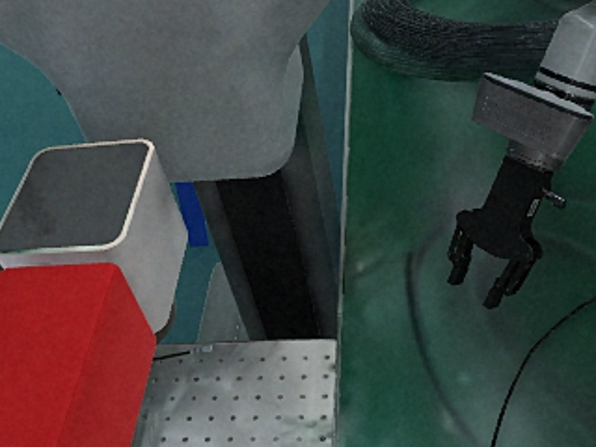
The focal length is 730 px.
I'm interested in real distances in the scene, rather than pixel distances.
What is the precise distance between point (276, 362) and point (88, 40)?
0.421m

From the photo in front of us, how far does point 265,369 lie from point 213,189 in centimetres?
26.8

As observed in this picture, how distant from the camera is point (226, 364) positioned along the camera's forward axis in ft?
2.794

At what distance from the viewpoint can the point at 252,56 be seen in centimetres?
61.2

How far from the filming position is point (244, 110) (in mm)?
649

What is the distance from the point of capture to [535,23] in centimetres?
113.3

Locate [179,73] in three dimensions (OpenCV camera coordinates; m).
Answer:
(-0.102, -0.129, 0.624)

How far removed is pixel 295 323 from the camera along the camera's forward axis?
3.868ft

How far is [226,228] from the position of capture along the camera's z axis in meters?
1.033

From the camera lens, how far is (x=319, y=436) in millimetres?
769

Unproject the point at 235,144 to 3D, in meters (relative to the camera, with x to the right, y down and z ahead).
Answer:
(-0.059, -0.074, 0.677)

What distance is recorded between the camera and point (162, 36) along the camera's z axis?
0.598 m

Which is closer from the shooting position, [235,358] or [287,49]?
[287,49]

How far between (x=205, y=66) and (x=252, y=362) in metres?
0.376

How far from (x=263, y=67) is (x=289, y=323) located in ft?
2.059

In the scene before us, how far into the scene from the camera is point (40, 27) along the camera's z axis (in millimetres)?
603

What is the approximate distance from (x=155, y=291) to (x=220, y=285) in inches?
39.62

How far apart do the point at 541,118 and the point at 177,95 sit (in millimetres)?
308

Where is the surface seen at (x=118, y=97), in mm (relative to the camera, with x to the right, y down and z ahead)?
(-162, -113, 649)
